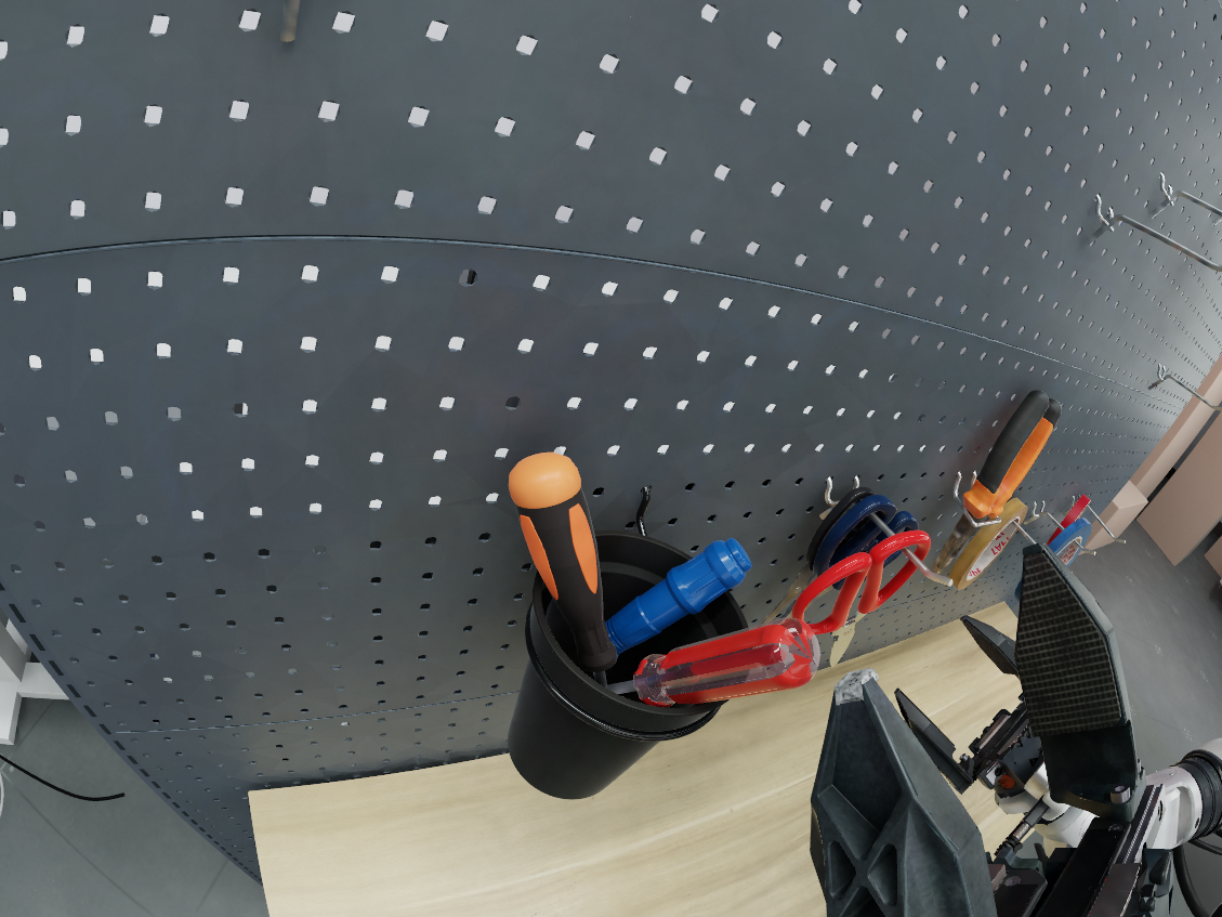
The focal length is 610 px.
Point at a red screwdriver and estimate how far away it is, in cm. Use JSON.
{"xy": [784, 644], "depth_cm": 17.0}
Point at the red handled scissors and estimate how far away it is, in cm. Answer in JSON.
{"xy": [837, 627], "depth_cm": 35.6}
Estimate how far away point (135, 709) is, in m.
0.262
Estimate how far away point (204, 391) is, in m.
0.166
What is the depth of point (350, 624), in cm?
28.0
